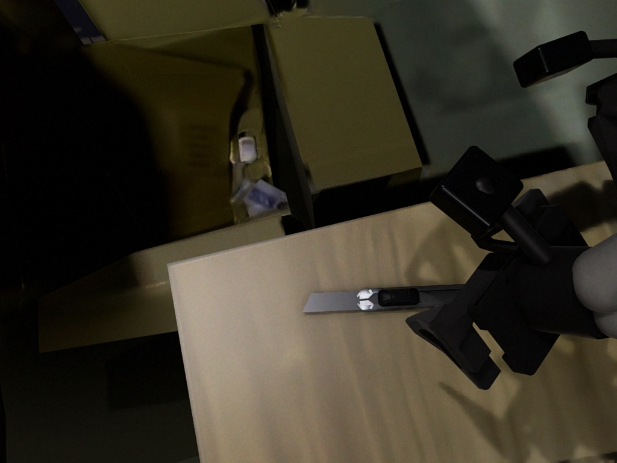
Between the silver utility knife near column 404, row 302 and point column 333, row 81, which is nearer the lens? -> The silver utility knife near column 404, row 302.
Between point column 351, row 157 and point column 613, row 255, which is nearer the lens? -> Point column 613, row 255.
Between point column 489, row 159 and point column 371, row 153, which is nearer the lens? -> Point column 489, row 159.
